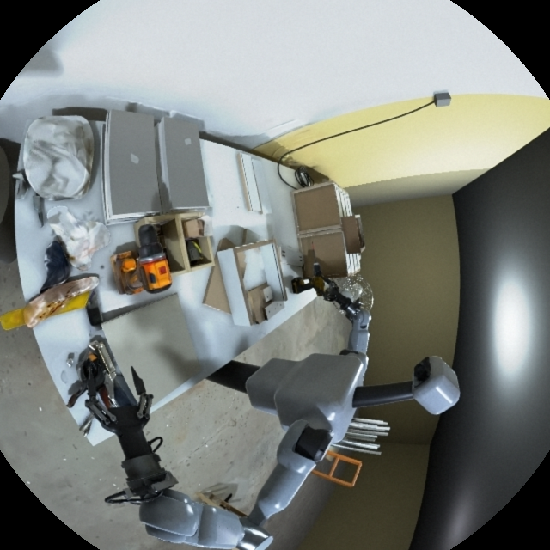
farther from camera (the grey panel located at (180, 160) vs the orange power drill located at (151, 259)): the grey panel
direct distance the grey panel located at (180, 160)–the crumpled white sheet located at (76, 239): 38.7 centimetres
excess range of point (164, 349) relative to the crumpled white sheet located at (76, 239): 19.3 centimetres
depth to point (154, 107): 61.4 centimetres
